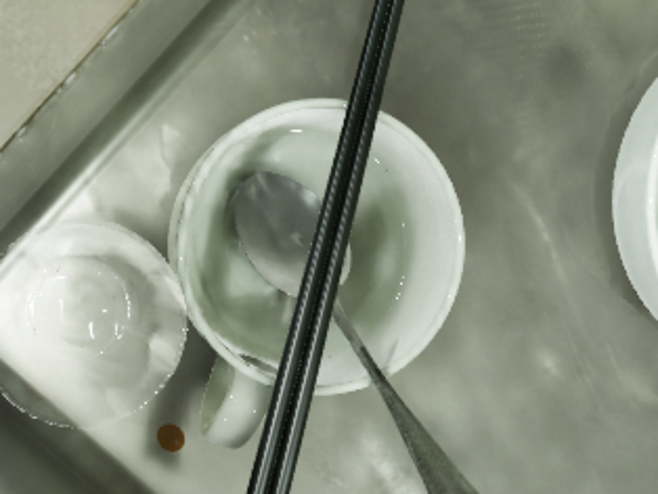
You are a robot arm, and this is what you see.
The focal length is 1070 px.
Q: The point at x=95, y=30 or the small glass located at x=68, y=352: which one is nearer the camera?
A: The point at x=95, y=30, it seems.
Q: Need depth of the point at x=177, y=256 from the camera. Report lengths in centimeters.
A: It's roughly 38.5 centimeters from the lens.
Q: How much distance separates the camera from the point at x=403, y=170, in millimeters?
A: Roughly 437 millimeters from the viewpoint.
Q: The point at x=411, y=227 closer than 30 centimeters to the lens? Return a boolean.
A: False
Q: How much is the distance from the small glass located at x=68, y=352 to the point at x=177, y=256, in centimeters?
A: Close to 8.3 centimeters.
